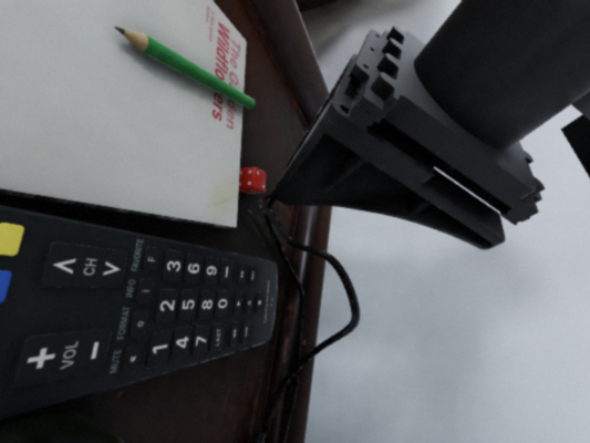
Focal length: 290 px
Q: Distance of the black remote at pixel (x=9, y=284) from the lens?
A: 0.069 m
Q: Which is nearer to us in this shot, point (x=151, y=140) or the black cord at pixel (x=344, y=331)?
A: point (x=151, y=140)
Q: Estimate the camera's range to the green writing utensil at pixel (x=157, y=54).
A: 0.120 m
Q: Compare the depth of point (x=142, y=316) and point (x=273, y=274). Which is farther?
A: point (x=273, y=274)
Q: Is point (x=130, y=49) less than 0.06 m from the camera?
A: no
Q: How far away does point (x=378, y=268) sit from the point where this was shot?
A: 0.291 m
